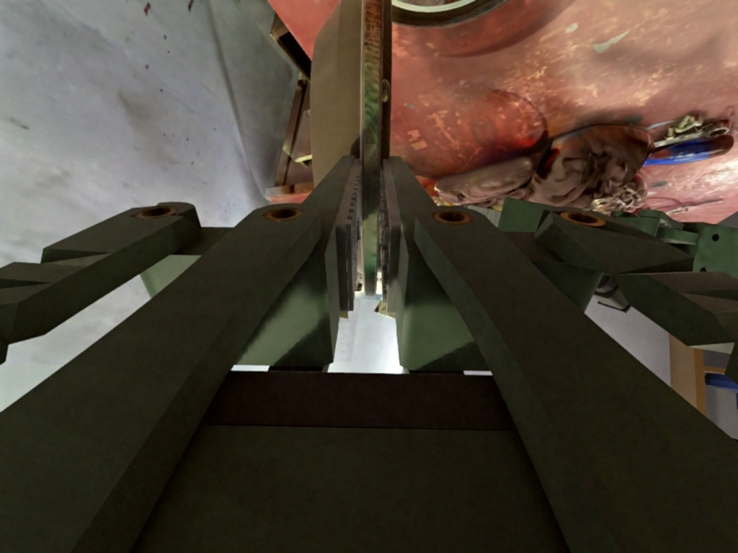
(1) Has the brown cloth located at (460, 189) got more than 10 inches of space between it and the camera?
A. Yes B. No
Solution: A. Yes
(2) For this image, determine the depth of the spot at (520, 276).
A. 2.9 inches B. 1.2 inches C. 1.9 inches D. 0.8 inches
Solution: B. 1.2 inches
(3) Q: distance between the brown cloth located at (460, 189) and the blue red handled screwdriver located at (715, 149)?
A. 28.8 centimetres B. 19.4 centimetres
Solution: A. 28.8 centimetres
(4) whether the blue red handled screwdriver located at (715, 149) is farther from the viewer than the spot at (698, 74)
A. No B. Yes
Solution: B. Yes
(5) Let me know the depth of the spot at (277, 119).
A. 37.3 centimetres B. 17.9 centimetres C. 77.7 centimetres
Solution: C. 77.7 centimetres
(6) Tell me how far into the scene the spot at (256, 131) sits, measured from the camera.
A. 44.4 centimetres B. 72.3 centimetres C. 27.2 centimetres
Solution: B. 72.3 centimetres
